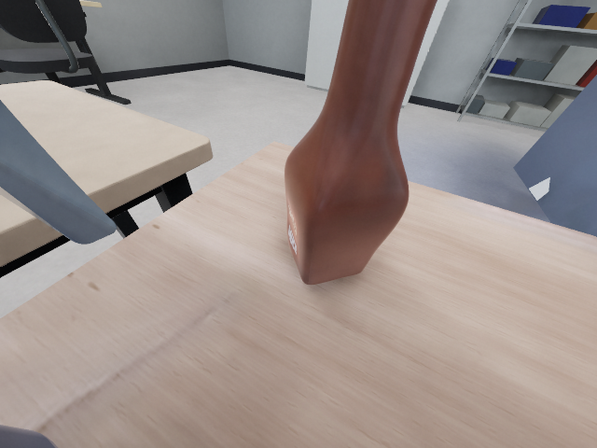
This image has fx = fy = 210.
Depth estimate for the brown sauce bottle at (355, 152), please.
about 5.2 cm
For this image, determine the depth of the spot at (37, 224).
about 14.4 cm
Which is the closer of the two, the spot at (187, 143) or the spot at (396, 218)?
the spot at (396, 218)
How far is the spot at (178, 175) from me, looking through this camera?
about 22.4 cm
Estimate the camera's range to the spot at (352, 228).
about 6.3 cm
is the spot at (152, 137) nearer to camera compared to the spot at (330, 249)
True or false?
false
